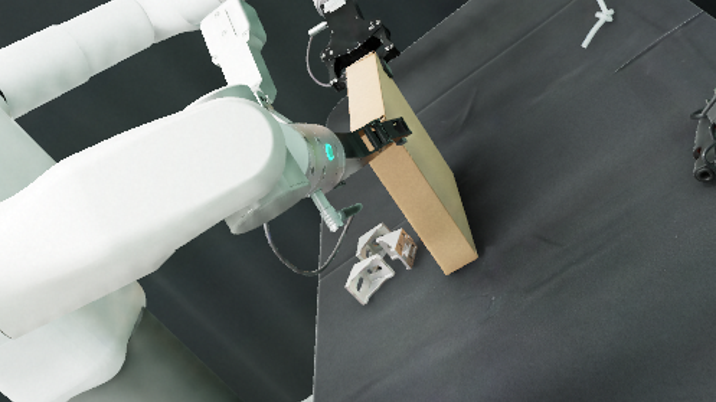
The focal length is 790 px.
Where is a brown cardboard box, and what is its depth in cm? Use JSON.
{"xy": [411, 173], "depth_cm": 81.3}
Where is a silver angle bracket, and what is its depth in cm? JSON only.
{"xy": [378, 280], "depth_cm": 97.1}
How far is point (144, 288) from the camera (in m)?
2.09
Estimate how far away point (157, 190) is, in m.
0.44
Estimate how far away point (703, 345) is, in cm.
59.9
